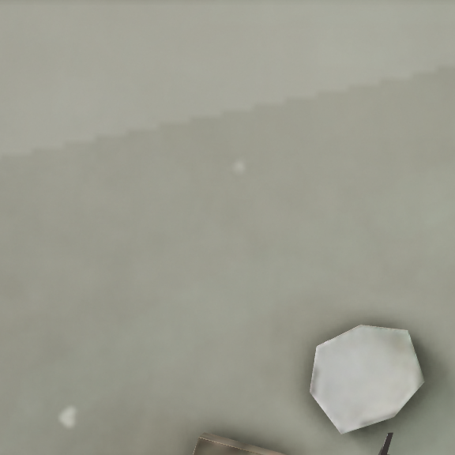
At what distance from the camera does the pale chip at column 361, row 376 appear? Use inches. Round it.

About 5 in

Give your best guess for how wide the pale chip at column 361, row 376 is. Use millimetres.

About 24 mm

